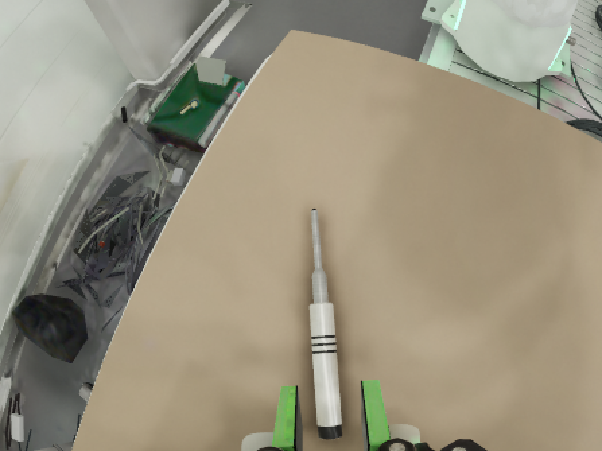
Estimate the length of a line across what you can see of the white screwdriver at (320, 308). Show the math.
Real size ≈ 13.0 cm
Opposite edges: (314, 208), (330, 438)
Size in pixels = sqrt((330 - 314)^2 + (438 - 208)^2) = 231 px
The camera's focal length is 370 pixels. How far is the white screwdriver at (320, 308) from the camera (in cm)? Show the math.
Depth = focal length * real size / size in pixels = 370 * 13.0 / 231 = 20.8 cm
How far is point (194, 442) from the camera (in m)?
0.191
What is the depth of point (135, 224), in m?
1.217
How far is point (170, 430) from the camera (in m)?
0.193
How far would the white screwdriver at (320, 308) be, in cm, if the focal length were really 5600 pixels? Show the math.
Depth = focal length * real size / size in pixels = 5600 * 13.0 / 231 = 315.2 cm
